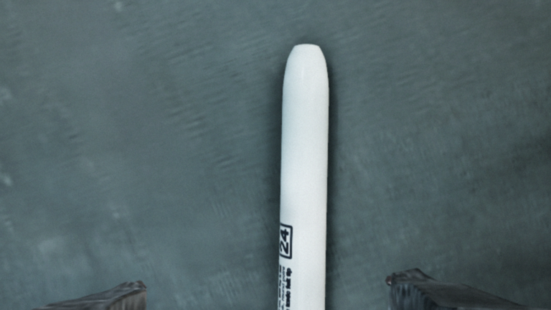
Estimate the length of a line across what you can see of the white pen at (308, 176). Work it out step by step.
Actual span ≈ 1.1 cm
Edge pixels: (280, 176), (326, 177)
Apparent span = sqrt((326 - 280)^2 + (177 - 176)^2) = 46 px
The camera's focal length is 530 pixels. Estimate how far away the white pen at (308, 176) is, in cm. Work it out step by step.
Depth = focal length * actual span / apparent span = 530 * 1.1 / 46 = 12.7 cm
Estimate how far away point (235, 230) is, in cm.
13.8
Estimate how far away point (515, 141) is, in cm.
13.6
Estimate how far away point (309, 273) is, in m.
0.127
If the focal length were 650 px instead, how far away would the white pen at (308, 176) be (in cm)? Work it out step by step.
Depth = focal length * actual span / apparent span = 650 * 1.1 / 46 = 15.5 cm
